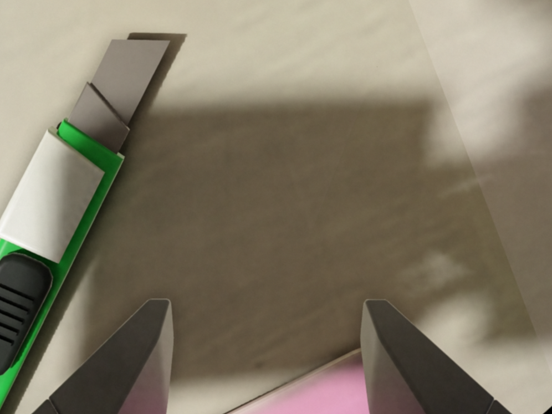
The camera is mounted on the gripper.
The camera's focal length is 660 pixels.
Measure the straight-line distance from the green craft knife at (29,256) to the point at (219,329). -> around 1.9 in
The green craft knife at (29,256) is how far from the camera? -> around 5.3 in
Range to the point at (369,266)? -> around 6.3 in
